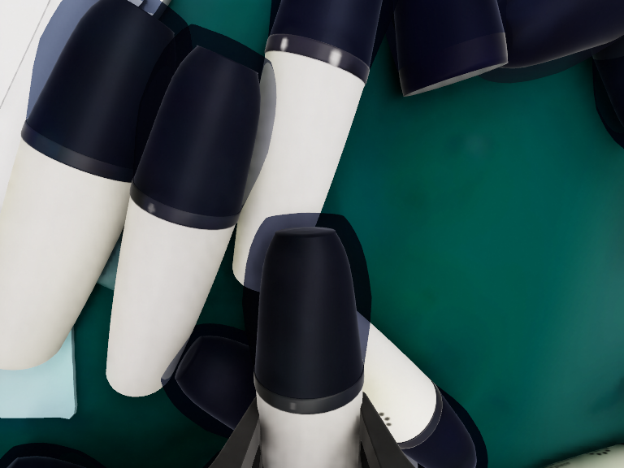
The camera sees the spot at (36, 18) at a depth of 11cm.
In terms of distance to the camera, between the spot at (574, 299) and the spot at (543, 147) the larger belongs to the spot at (574, 299).
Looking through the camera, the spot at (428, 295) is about 17cm away.
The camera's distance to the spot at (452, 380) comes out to 19cm.
